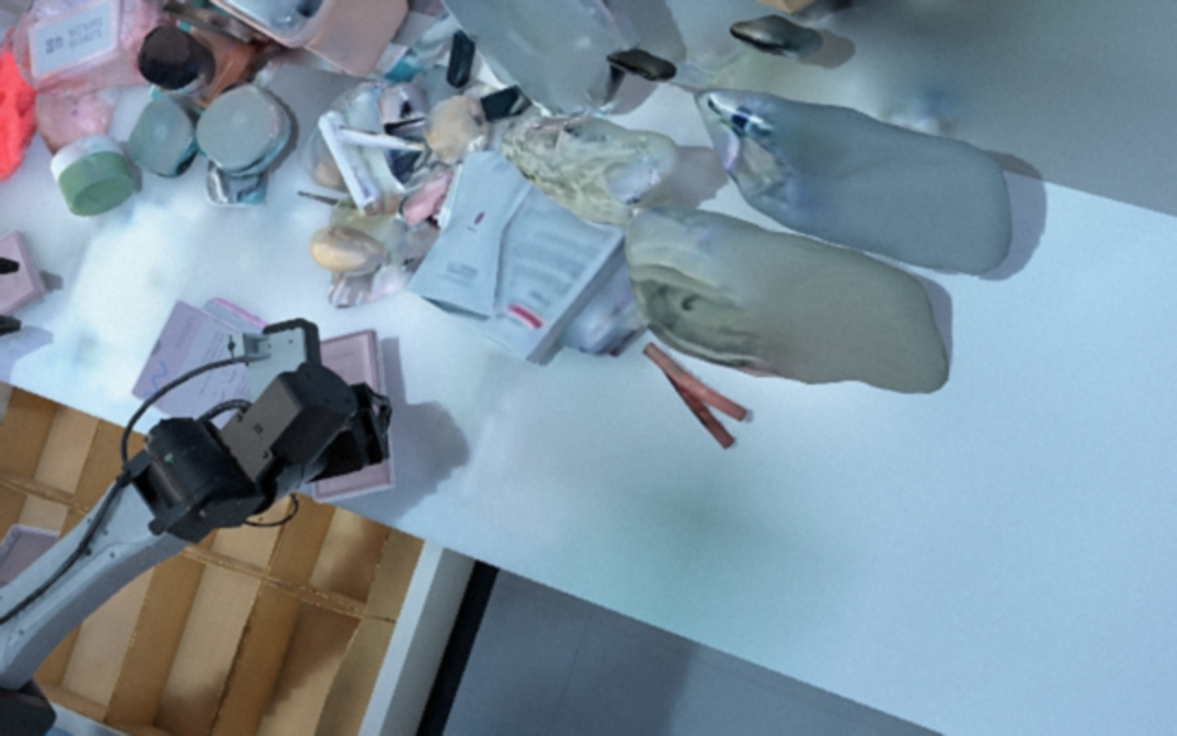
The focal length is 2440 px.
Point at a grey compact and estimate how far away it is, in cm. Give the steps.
Location: (238, 137)
Edges: (213, 160), (273, 99)
Span in pixels = √((273 - 213)² + (160 - 99)²) = 86 px
True span ≈ 7.7 cm
Depth = focal length × true span / span in pixels = 2440 × 7.7 / 86 = 218.5 cm
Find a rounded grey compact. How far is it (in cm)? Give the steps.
Location: (151, 138)
Edges: (149, 172), (183, 103)
Span in pixels = √((183 - 149)² + (172 - 103)²) = 77 px
True span ≈ 7.1 cm
Depth = focal length × true span / span in pixels = 2440 × 7.1 / 77 = 225.0 cm
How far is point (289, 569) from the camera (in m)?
2.270
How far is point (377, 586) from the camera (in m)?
2.205
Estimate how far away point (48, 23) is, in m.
2.298
